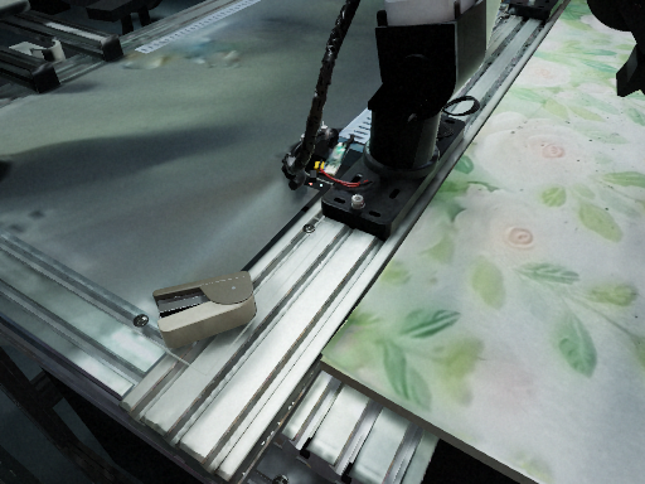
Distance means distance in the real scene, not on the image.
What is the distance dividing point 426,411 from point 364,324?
0.074 meters

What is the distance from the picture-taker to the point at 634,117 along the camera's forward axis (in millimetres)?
553

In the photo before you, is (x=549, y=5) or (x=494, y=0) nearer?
(x=494, y=0)

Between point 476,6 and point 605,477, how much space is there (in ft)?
1.061

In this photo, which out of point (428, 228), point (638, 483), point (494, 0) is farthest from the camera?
point (494, 0)

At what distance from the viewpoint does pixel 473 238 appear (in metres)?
0.406

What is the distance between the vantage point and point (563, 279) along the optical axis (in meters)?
0.373

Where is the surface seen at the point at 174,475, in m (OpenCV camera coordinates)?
(-0.239, 0.377, 0.761)

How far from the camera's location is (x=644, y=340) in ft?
1.088

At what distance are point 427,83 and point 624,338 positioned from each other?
0.760ft

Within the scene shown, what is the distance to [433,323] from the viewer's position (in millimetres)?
343

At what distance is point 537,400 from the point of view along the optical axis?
0.300 m

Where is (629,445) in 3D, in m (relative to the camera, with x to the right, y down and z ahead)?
(0.181, 0.120, 0.279)

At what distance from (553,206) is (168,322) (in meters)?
0.351

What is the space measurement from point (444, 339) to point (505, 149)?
0.265 meters

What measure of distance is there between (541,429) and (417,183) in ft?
0.748

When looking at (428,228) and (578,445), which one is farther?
(428,228)

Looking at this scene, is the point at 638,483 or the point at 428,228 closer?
the point at 638,483

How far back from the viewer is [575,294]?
362mm

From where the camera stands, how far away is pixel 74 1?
1.476m

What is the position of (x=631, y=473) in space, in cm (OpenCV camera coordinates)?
(17.6, 13.1, 26.8)

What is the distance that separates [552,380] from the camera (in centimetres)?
31.0

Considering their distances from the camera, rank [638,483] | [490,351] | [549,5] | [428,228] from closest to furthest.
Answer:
[638,483]
[490,351]
[428,228]
[549,5]
